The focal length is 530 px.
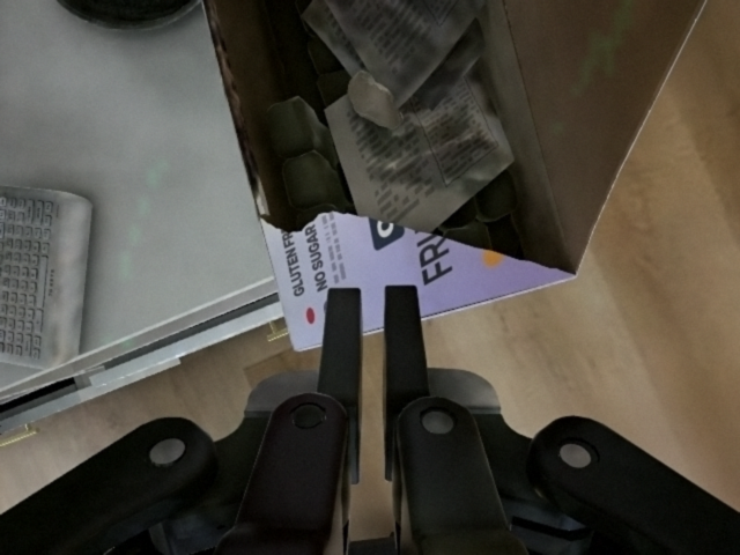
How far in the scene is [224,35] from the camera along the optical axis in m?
0.273

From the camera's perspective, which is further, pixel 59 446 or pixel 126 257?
pixel 59 446

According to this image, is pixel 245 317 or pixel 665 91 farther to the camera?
pixel 665 91

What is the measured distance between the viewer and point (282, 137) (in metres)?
0.281

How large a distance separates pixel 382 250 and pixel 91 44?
325 mm

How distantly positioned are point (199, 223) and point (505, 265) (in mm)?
256

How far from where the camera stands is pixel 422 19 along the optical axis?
277mm

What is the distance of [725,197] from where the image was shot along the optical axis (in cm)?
91.4

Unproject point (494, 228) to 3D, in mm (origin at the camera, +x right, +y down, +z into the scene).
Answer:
(81, -32, 345)

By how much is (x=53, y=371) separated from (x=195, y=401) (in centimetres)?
45.7

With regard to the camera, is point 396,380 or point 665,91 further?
point 665,91

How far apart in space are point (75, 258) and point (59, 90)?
0.136 metres

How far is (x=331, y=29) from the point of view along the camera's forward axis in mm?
329

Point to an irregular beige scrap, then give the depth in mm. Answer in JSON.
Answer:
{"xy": [371, 103], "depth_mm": 275}

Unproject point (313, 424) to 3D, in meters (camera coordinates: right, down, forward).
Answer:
(-0.008, 0.021, 0.076)

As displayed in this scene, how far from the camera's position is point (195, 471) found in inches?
2.75

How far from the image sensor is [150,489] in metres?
0.067

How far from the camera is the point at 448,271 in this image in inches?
9.55
